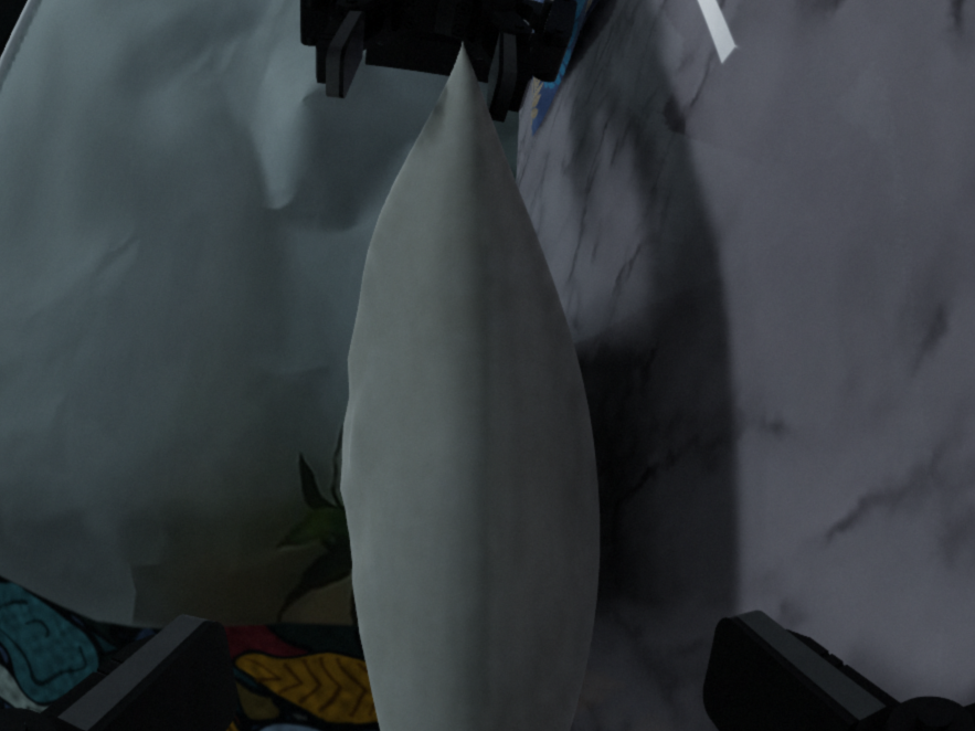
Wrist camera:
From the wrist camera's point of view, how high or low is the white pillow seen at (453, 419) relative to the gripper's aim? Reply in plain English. 4.2 cm up.
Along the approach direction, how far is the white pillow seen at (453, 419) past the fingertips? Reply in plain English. About 3.7 cm, forward only.
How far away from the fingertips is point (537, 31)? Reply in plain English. 25.7 cm, roughly.
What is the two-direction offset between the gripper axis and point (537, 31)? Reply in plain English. Go 3.7 cm right and 22.0 cm up.
